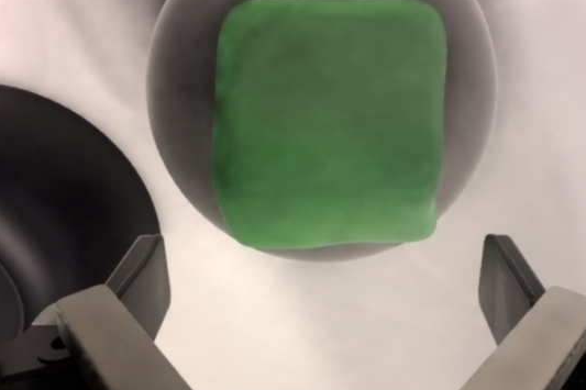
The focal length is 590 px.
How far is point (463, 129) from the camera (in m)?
0.235
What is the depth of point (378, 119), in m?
0.186
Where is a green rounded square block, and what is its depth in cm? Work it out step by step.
Location: (350, 113)
Edges: (213, 120), (442, 125)
Apparent size = √((442 - 213)² + (125 - 120)²) = 229 px
Real size ≈ 7.4 cm
Depth = focal length × real size / apparent size = 590 × 7.4 / 229 = 19.1 cm
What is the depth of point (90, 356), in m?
0.093
